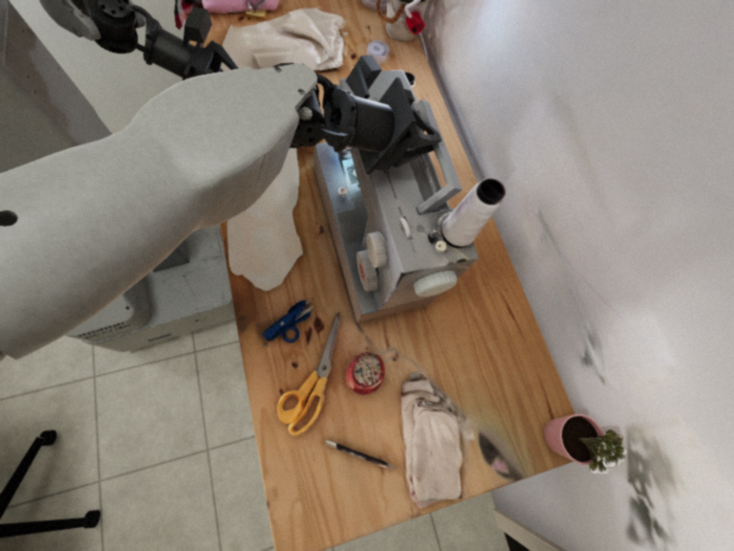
Of the pair the white thread cone @ (x=464, y=231) and the small potted plant @ (x=577, y=441), the one farther out is the small potted plant.
The real-world distance between the off-white folded cloth @ (x=427, y=457) and the white thread cone @ (x=464, y=231) is approximately 43 centimetres.
The depth of the office chair @ (x=93, y=522) minus the depth of the red pincushion @ (x=362, y=373) comes out to 54 centimetres.
Seen from the camera, of pixel (x=375, y=225) and the blue thread snips @ (x=273, y=330) the further one is the blue thread snips @ (x=273, y=330).
From the viewpoint, pixel (x=242, y=437) is farther than the off-white folded cloth @ (x=427, y=457) by approximately 70 centimetres.
Taking depth into account, the yellow handled scissors @ (x=324, y=367) and the red pincushion @ (x=362, y=373) are 9 centimetres apart.
The straight-line distance between the blue thread snips @ (x=273, y=330) and the office chair @ (x=93, y=522) is 110 centimetres.
Depth-wise, the yellow handled scissors @ (x=324, y=367) exceeds pixel (x=426, y=117) by 19 centimetres.
